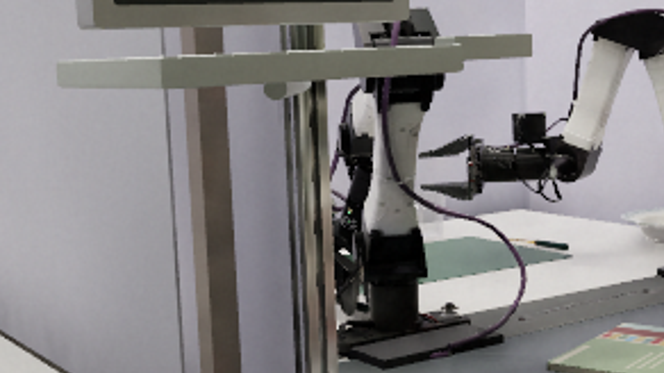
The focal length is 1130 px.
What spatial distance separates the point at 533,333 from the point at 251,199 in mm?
510

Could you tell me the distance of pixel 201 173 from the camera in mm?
1019

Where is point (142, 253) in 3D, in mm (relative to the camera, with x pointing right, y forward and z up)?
(-191, 1141, -68)

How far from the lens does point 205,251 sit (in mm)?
1027

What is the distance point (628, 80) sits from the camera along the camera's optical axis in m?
2.298

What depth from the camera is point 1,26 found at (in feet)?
4.793

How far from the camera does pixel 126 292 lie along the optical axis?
118.8cm

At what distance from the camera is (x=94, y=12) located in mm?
601

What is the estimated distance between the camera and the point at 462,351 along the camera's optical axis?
136.2 centimetres

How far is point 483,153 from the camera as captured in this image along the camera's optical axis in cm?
189.1

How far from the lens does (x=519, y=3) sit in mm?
2534

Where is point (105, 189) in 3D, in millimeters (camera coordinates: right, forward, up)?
(-241, 1208, -4)

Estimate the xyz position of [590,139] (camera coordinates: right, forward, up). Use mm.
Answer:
(415, 1805, 75)

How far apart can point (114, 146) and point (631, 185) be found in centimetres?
142.6
